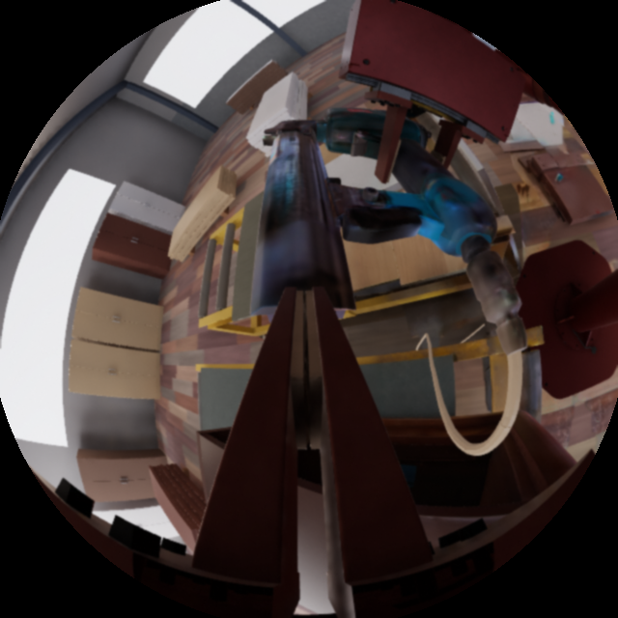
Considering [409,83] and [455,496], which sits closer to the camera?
[409,83]

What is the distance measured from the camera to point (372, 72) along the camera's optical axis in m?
0.08

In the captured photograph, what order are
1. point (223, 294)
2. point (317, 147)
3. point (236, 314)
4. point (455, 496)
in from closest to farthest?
1. point (317, 147)
2. point (455, 496)
3. point (236, 314)
4. point (223, 294)

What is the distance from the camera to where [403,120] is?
4.21 inches

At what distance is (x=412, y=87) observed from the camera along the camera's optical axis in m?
0.08

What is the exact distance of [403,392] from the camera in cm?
46.1

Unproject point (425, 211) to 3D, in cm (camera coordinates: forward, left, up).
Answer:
(10.0, -6.2, 5.2)

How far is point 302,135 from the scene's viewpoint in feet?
0.49

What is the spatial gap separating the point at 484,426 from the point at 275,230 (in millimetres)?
473

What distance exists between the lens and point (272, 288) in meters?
0.07

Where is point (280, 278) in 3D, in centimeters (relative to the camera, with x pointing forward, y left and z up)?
(7.3, 1.0, 1.0)

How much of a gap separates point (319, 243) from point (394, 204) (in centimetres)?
5.3

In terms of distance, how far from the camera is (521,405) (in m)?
0.29

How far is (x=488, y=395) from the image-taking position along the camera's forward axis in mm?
717

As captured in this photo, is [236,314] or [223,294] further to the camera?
[223,294]

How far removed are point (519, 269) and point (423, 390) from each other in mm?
821

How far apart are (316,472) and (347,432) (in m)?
0.63
